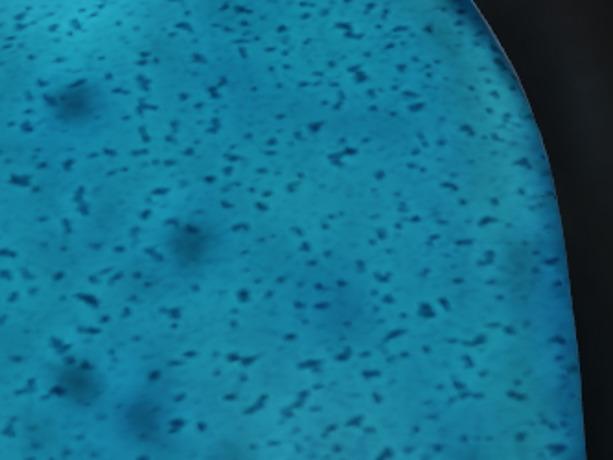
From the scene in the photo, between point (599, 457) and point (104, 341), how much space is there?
0.136 feet

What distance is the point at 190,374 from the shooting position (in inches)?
4.70

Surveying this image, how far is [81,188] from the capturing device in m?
0.13

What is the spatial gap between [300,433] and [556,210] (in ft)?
0.09

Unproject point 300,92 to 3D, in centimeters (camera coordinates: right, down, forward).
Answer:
(0.0, -1.1, 13.4)

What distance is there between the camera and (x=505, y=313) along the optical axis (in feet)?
0.41

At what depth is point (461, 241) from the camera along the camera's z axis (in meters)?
0.13

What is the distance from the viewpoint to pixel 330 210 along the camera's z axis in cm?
12.8

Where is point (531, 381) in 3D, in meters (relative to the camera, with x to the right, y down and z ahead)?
(0.016, 0.011, 0.120)

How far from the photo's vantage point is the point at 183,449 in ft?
0.38

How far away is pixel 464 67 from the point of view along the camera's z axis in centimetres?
13.7

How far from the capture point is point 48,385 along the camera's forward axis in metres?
0.12

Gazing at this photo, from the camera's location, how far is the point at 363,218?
5.03 inches

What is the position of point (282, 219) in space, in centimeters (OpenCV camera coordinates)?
(-0.2, -0.1, 12.7)

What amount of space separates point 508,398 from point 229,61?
3.7 cm

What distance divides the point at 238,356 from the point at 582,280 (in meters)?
0.04
